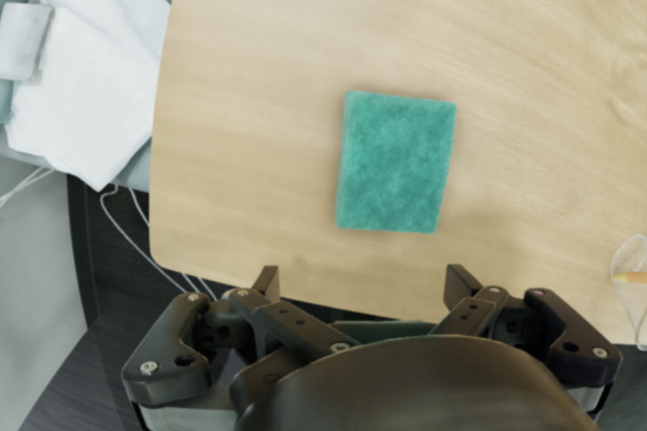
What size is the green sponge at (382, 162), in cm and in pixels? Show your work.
True size ≈ 6.2 cm
Edges: (339, 158), (448, 168)
Size in the image = √((448 - 339)² + (168 - 158)²) = 109 px
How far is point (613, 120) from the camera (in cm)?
18.1
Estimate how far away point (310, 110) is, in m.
0.19
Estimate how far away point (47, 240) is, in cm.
79.9
